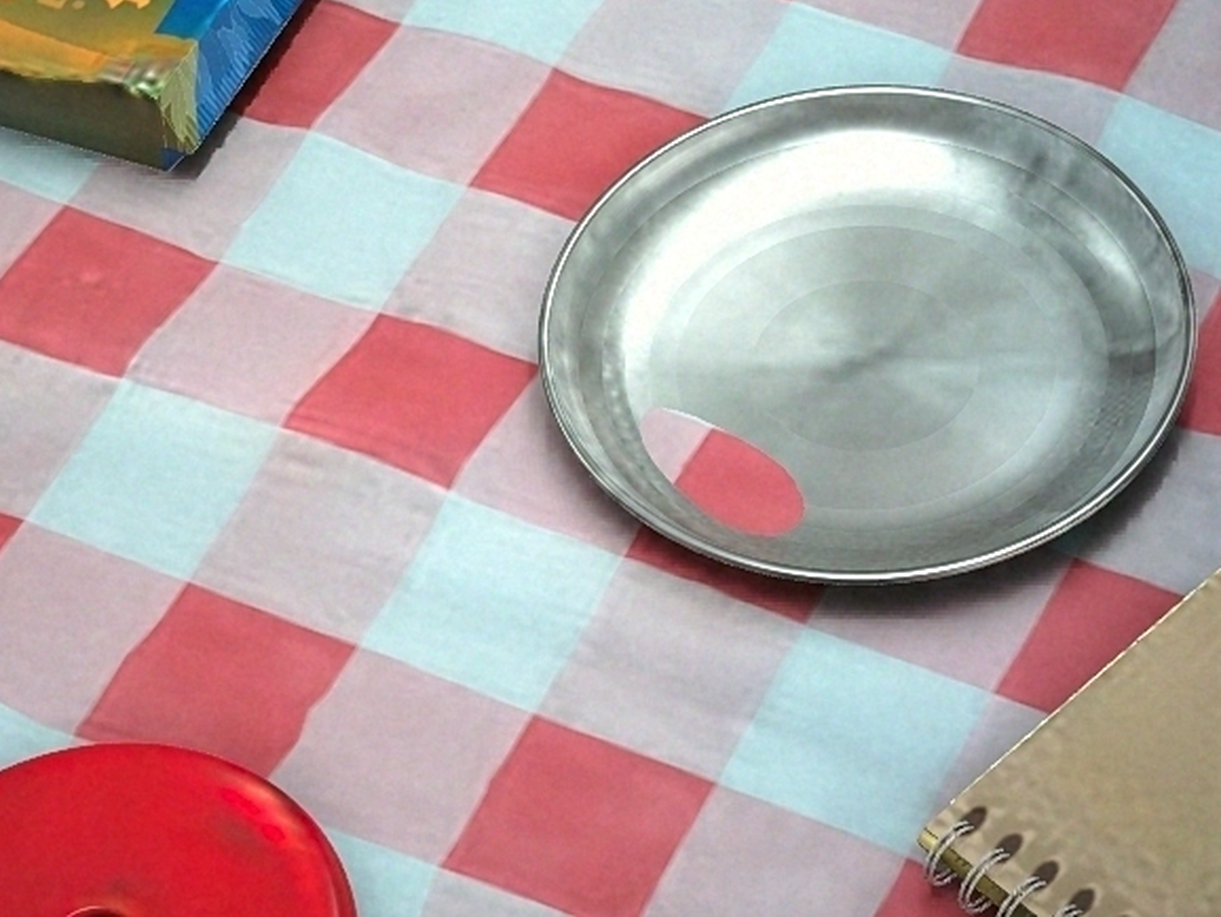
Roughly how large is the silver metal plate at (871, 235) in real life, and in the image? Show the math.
Actual size ≈ 13.7 cm
Edges: (539, 334), (1197, 334)
Size in the image = 1197 − 539 = 658 px
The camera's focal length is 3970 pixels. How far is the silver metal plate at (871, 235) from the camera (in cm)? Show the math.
Distance = focal length × actual size ÷ size in the image = 3970 × 13.7 ÷ 658 = 82.7 cm
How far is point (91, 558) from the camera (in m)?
0.817
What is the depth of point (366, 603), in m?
0.803
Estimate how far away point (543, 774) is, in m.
0.773
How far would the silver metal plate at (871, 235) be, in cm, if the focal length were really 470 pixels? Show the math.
Distance = focal length × actual size ÷ size in the image = 470 × 13.7 ÷ 658 = 9.8 cm
